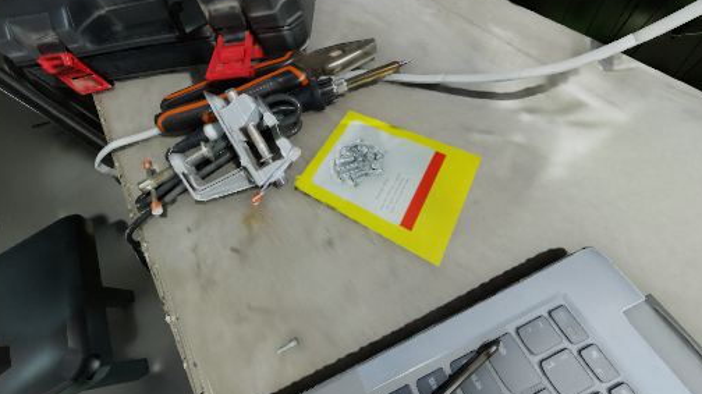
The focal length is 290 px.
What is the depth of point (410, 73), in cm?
24.2
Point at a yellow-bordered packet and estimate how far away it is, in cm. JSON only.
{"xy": [417, 202], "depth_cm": 19.1}
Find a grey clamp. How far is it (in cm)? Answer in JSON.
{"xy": [275, 164], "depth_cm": 20.0}
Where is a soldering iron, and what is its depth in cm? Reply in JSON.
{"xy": [315, 96], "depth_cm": 22.7}
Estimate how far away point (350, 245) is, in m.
0.19
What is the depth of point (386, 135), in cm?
21.8
